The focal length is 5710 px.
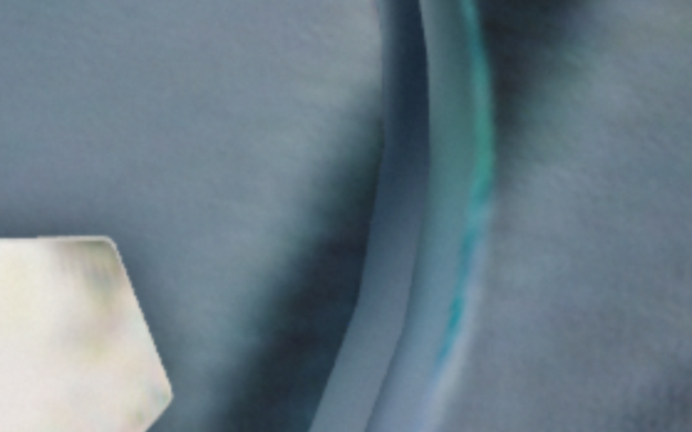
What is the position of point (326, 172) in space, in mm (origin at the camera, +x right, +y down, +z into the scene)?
(-4, -9, 1119)

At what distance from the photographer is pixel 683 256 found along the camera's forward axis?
112.6 centimetres

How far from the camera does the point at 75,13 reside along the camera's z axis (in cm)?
111.9

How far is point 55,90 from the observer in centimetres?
111.4

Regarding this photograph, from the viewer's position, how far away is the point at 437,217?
1.121m

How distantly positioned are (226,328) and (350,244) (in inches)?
1.19

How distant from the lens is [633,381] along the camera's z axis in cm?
111.7

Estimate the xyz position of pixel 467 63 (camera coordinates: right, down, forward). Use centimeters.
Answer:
(2.4, -3.0, 113.0)

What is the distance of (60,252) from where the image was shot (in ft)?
3.592

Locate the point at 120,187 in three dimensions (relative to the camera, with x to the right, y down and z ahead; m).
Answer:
(-0.044, -0.006, 1.112)

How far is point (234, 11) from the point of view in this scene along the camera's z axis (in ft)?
3.690

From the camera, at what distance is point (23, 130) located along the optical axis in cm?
111.1

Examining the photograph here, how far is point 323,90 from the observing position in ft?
3.687

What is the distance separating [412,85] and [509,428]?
0.231 ft
